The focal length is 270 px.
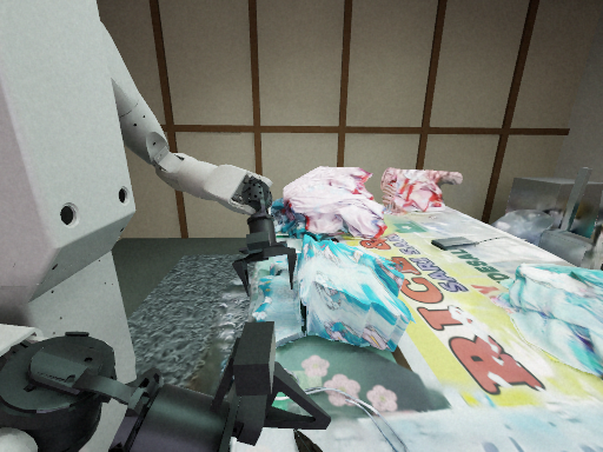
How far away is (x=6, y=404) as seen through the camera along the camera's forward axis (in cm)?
16.1

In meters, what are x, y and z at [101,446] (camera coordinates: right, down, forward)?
(-0.356, 0.394, 0.489)

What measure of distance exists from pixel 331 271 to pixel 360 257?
64 millimetres

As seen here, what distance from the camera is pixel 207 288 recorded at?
2175 millimetres

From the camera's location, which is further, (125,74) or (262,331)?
(125,74)

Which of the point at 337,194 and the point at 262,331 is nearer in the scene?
the point at 262,331

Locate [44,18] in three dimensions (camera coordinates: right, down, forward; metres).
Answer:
(-0.294, -0.237, 0.313)

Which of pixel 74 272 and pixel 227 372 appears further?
pixel 74 272

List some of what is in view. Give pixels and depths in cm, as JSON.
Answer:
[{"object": "light blue floral garment", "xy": [280, 291], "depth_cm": 63.3}, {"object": "small black box", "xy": [455, 244], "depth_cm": 93.3}]

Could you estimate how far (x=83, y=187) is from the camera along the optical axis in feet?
1.214

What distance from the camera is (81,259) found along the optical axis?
1.371 ft

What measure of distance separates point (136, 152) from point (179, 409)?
2.490 feet

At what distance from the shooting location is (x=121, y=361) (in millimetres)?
549

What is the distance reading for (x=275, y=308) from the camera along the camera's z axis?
1.867ft

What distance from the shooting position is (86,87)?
0.378 metres

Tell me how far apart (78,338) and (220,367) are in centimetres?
141.0

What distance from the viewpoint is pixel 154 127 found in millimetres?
733

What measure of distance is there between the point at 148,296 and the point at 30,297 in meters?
1.951
